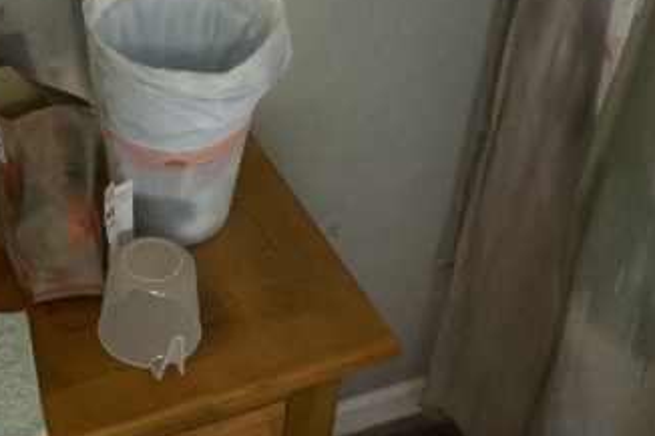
lens-to-crumpled bag at 35,228 distance: 2.11 meters
the plastic measuring jug at 147,290 breadth: 0.12 meters
3D dist the crumpled bag at 35,228 to the plastic measuring jug at 147,290: 0.17 meters
